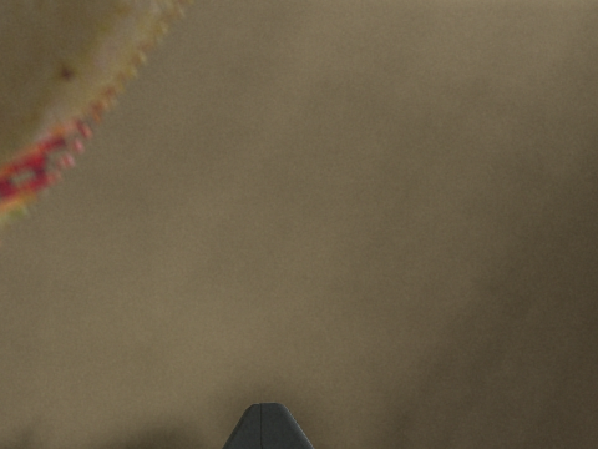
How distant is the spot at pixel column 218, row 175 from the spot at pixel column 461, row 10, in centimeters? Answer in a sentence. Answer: The vector from the spot at pixel column 461, row 10 to the spot at pixel column 218, row 175 has a length of 4 cm.
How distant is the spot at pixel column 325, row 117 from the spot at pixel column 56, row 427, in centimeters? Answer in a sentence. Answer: The vector from the spot at pixel column 56, row 427 to the spot at pixel column 325, row 117 has a length of 6 cm.
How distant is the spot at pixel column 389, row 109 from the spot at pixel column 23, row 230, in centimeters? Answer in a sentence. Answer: The vector from the spot at pixel column 23, row 230 to the spot at pixel column 389, row 109 has a length of 5 cm.
